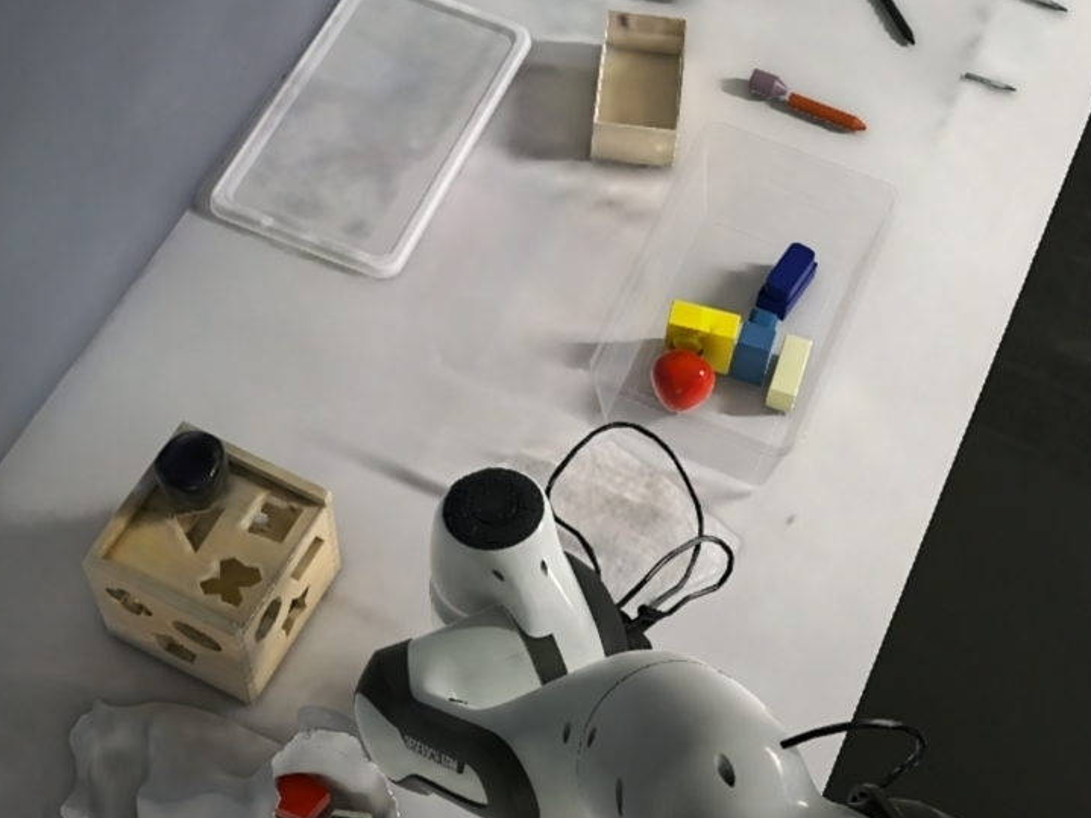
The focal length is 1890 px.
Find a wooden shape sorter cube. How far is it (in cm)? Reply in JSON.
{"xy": [181, 595], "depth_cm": 145.7}
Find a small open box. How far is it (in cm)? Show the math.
Pixel: (631, 56)
Opposite edges: (598, 83), (681, 92)
Apparent size = sqrt((681 - 598)^2 + (92 - 83)^2) = 83 px
Physical size ≈ 8.6 cm
Distance = focal length * physical size / apparent size = 1890 * 8.6 / 83 = 195.8 cm
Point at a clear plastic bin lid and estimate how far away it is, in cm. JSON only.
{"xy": [330, 172], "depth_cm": 185.2}
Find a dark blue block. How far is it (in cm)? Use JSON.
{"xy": [800, 275], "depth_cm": 178.0}
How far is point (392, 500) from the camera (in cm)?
166.4
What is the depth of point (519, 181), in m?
1.871
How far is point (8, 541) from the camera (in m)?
1.611
